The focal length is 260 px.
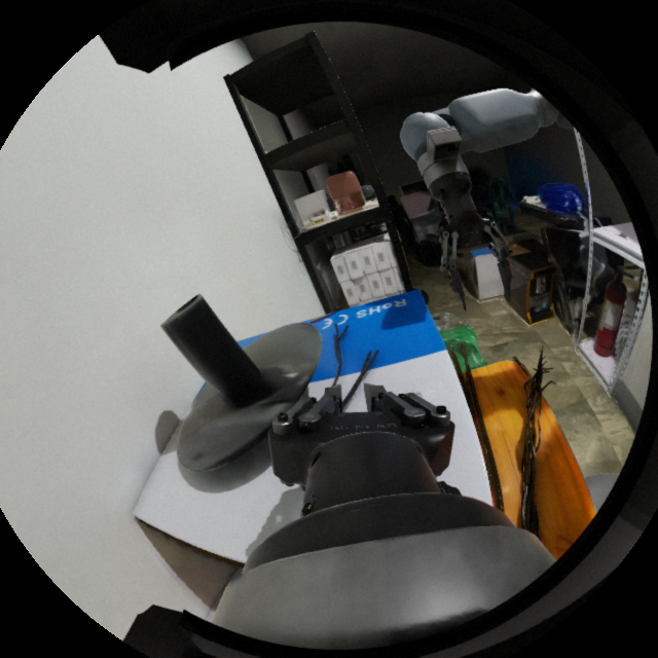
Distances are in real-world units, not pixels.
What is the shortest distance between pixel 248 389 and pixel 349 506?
24.6 cm

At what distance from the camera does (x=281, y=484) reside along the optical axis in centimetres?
19.1

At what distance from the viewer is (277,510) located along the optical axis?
0.169 metres

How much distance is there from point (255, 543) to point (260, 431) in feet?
0.318

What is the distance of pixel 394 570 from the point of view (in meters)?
0.021

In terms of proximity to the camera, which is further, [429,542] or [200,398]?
[200,398]

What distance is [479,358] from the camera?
866 millimetres

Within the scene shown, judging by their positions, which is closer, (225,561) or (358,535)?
(358,535)

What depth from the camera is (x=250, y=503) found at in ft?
0.594

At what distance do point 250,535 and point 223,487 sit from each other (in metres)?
0.064

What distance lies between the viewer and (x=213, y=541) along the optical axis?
15.2cm

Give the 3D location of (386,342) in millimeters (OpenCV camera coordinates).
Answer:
(70, 17, 312)

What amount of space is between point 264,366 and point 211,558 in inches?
13.04

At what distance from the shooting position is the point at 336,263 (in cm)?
106.5

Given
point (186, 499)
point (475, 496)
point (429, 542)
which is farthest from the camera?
point (186, 499)

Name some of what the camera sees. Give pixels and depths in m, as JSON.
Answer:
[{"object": "pink container", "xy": [345, 202], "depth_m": 0.975}, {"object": "red fire extinguisher", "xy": [610, 306], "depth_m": 0.728}, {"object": "dark grey disc", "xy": [282, 365], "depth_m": 0.277}]

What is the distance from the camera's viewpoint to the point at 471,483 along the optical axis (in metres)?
0.134

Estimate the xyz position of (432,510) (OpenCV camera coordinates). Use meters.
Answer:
(0.017, 0.031, 0.034)
